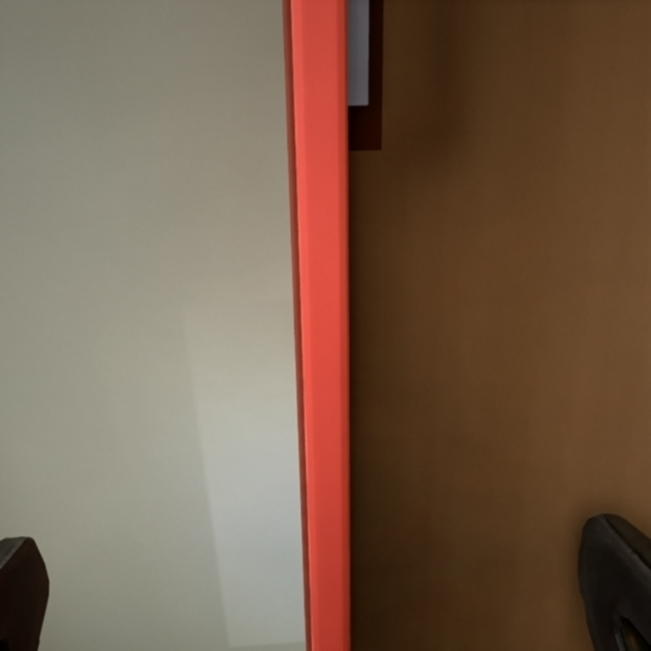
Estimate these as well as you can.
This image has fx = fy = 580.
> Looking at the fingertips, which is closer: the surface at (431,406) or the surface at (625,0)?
the surface at (431,406)
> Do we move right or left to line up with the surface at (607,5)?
right
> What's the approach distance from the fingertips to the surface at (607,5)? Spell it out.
two centimetres
